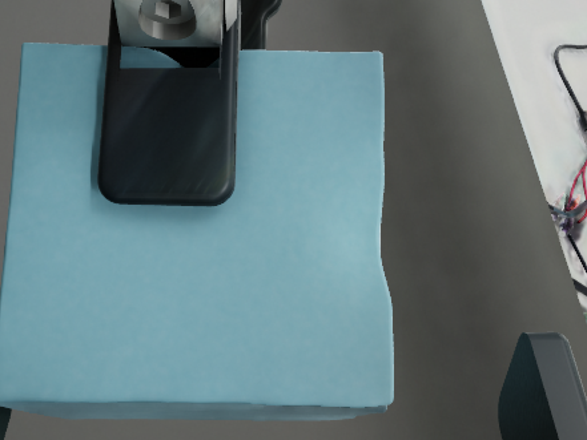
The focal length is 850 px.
i need the depth for the spot at (411, 214)
(in metres) 0.603 m
What's the depth of the blue block located at (92, 265) in this frame (metres)? 0.131 m
Distance of the spot at (308, 395) from the lens (metres)? 0.127 m
Please tell me the depth of the spot at (107, 180) as seen from the camera. (in metres) 0.133 m
I want to know how far the spot at (421, 44) is from the camera. (in metres) 0.715 m
i need the depth for the spot at (575, 435)
(in metres) 0.120 m
how far away is the spot at (348, 181) from the camera in this shot
(in metres) 0.137 m
